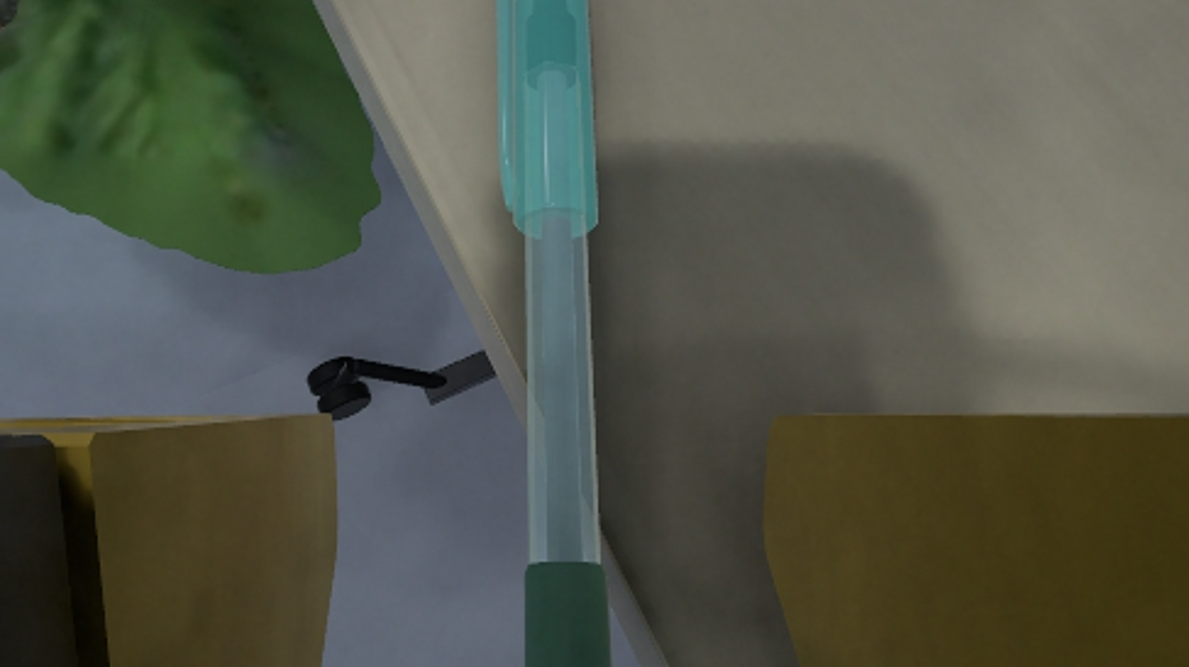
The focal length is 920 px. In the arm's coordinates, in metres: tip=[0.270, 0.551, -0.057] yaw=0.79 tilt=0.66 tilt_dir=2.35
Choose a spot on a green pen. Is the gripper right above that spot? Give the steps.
Green pen: pixel (550, 91)
Spot straight below the gripper: (544, 481)
Error right in the image ≈ 0.002 m
Error up in the image ≈ 0.048 m
Image right, in the arm's axes = (cos(yaw), sin(yaw)) = (cos(0.79), sin(0.79)) = (0.704, 0.710)
Image up, in the arm's axes = (-sin(yaw), cos(yaw)) = (-0.710, 0.704)
Move = error right × image right + error up × image up = 0.002 × (0.704, 0.710) + 0.048 × (-0.710, 0.704) = (-0.033, 0.035) m
New position = tip + move = (0.270, 0.551) + (-0.033, 0.035) = (0.237, 0.586) m
Length of the move = √((-0.033)² + 0.035²) = 0.048 m
Lined up (within 0.02 m)? 0.048 ≥ 0.02, so no
